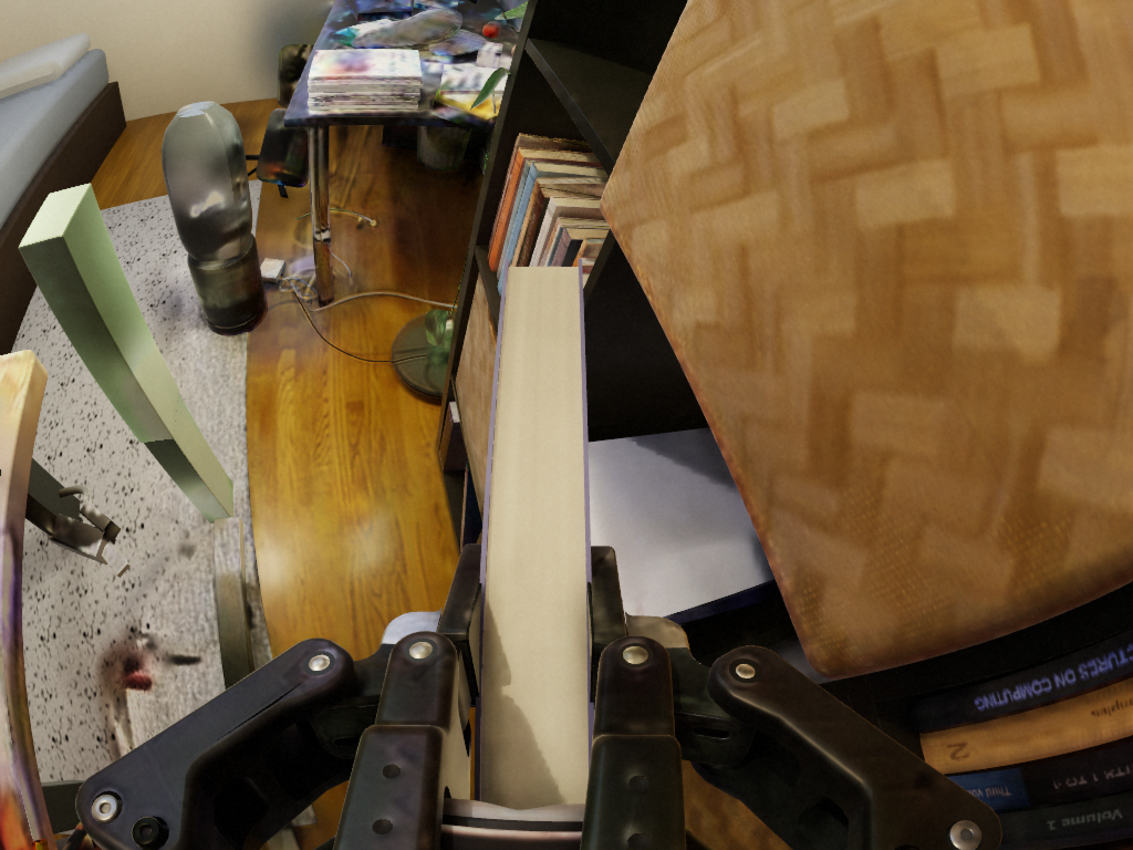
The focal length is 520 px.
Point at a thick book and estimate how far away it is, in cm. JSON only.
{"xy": [539, 669], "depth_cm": 10.0}
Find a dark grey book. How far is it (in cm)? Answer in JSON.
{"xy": [1004, 812], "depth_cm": 13.2}
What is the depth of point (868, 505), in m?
0.16
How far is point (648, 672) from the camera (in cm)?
7.8
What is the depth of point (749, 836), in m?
0.29
